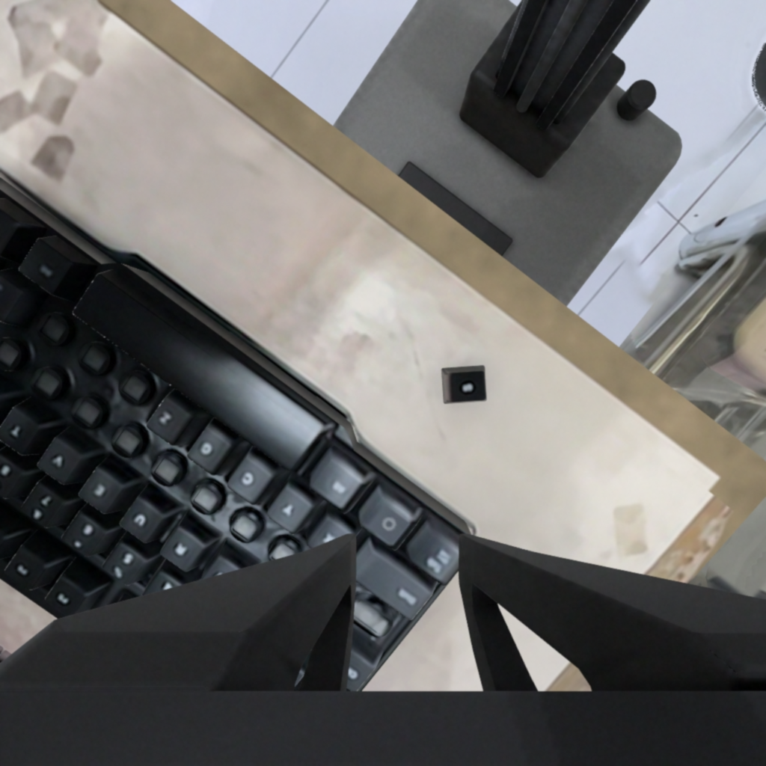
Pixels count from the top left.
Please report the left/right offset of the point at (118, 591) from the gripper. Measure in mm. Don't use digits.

Left: one hundred seventeen millimetres.

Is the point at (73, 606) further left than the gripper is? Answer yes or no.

Yes.

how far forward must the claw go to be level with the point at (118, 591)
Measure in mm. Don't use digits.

Forty-five millimetres.

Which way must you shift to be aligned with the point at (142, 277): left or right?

Left.

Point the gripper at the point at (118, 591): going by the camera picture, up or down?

Down.

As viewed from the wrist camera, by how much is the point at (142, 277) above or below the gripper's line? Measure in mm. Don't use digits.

Up: eighty-seven millimetres.

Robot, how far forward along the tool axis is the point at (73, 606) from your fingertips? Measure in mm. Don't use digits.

Thirty-eight millimetres.

